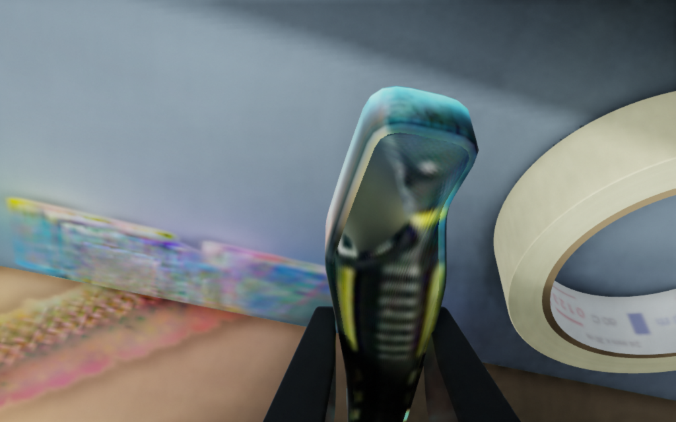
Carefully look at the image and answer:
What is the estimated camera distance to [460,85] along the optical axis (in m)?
0.147

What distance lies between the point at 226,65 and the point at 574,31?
8.8cm

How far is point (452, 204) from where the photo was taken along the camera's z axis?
0.177 meters

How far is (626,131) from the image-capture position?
143 millimetres

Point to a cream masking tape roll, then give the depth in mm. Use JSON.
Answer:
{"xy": [578, 335], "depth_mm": 187}

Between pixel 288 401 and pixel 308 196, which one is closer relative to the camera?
pixel 288 401

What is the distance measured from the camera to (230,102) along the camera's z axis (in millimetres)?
153

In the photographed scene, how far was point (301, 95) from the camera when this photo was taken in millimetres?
151

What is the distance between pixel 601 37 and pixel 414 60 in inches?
1.81

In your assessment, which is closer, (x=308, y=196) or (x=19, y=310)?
(x=308, y=196)

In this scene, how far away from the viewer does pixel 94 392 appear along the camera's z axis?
0.609 ft

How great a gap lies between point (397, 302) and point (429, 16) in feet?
0.247

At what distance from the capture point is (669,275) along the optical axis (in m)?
0.198

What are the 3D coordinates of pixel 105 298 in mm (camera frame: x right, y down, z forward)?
(-89, 33, 211)

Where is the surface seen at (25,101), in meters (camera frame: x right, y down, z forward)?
(-0.088, -0.031, 0.155)

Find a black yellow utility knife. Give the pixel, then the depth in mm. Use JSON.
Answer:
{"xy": [373, 218], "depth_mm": 82}

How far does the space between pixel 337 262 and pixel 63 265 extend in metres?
0.153

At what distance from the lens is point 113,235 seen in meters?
0.192
